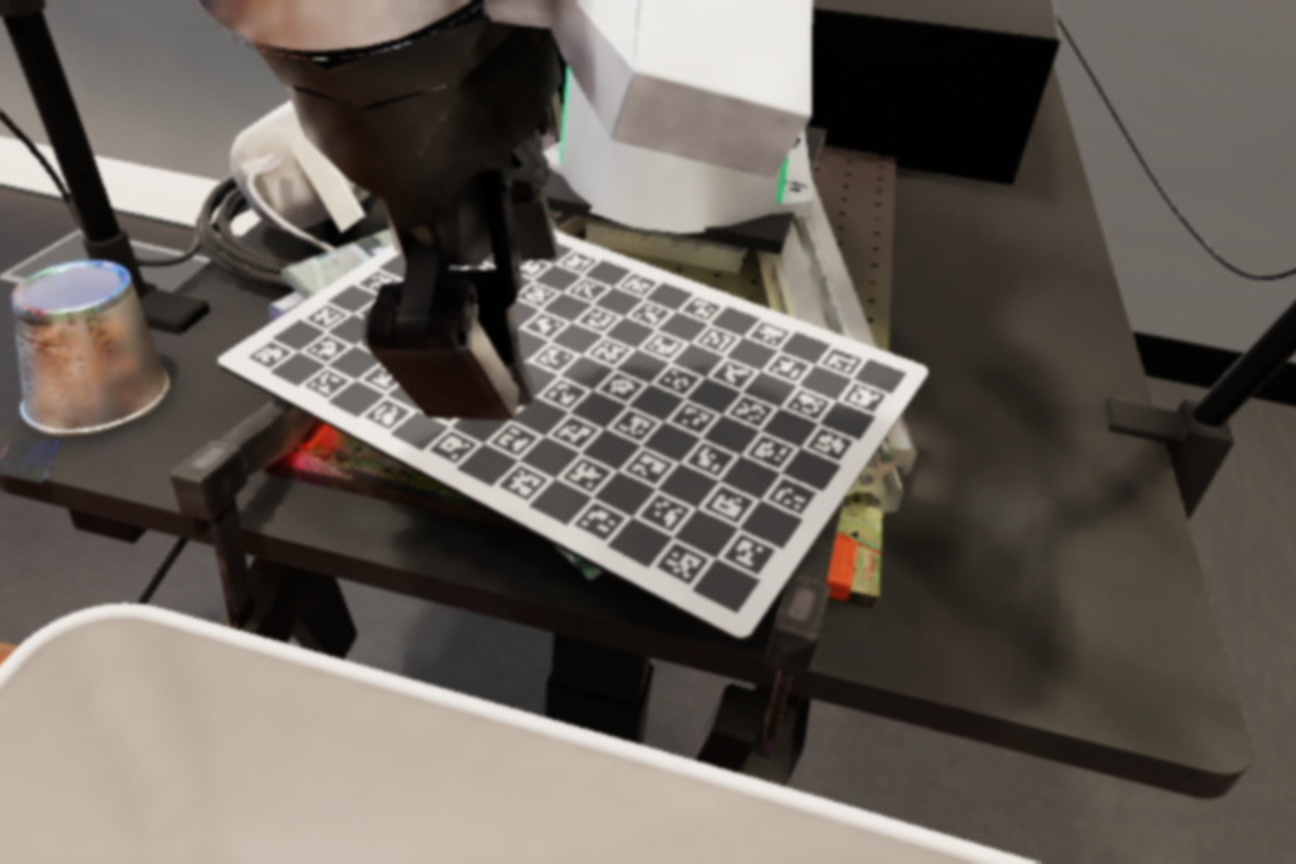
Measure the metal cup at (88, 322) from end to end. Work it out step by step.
True size ≈ 9.2 cm
Opposite edges: (84, 260), (97, 431)
Apparent size = √((97 - 84)² + (431 - 260)²) = 171 px
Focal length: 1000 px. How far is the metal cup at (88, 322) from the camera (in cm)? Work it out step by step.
Depth = focal length × true size / apparent size = 1000 × 9.2 / 171 = 53.8 cm
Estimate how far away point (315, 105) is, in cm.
24.3
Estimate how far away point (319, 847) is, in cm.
31.8
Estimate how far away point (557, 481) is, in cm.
43.6
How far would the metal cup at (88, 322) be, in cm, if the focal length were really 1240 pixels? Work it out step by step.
Depth = focal length × true size / apparent size = 1240 × 9.2 / 171 = 66.7 cm
